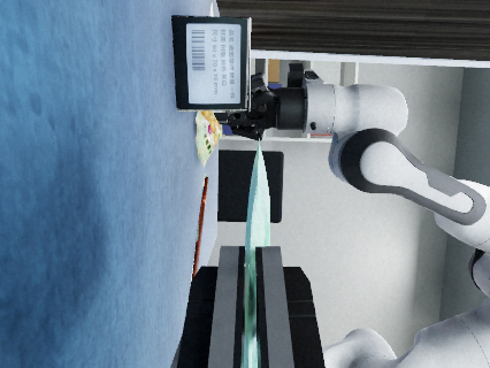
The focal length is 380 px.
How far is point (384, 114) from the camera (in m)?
0.646
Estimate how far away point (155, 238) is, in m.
0.362
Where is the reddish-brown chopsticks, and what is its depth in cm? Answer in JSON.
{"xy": [199, 223], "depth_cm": 65.6}
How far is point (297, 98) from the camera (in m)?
0.650
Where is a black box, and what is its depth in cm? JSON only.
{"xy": [208, 82], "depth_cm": 42.6}
